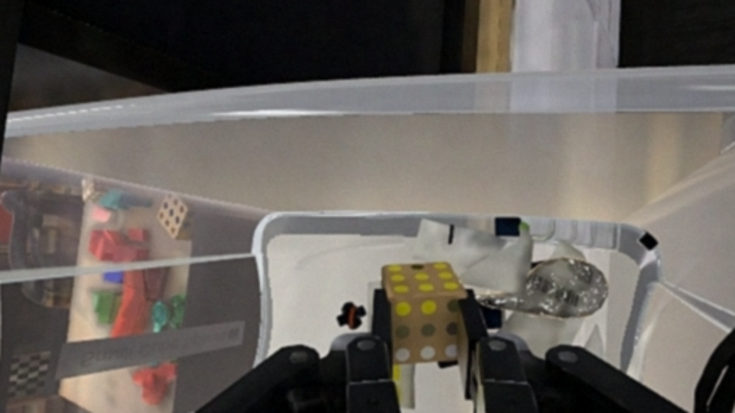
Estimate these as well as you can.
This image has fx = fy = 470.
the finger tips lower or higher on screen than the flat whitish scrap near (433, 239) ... Lower.
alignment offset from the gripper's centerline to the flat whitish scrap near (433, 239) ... Right by 2.4 centimeters / down by 5.4 centimeters.
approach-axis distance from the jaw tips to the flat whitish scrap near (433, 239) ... 23.4 centimeters.
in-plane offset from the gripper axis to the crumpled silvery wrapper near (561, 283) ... Right by 11.8 centimeters / down by 6.8 centimeters.
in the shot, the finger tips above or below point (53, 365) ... Above.
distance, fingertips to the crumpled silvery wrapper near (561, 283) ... 22.0 centimeters.
